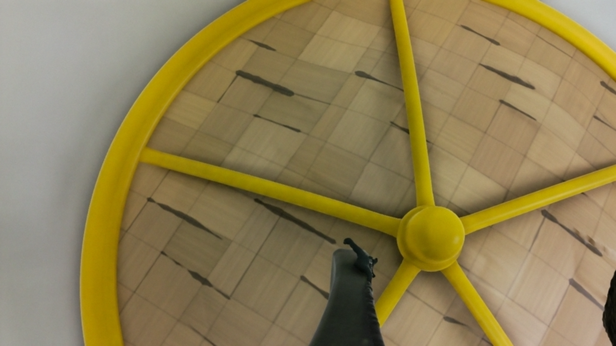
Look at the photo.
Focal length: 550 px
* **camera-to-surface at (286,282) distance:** 7 inches
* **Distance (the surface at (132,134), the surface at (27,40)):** 3 inches
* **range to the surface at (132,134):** 7 inches
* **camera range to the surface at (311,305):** 7 inches
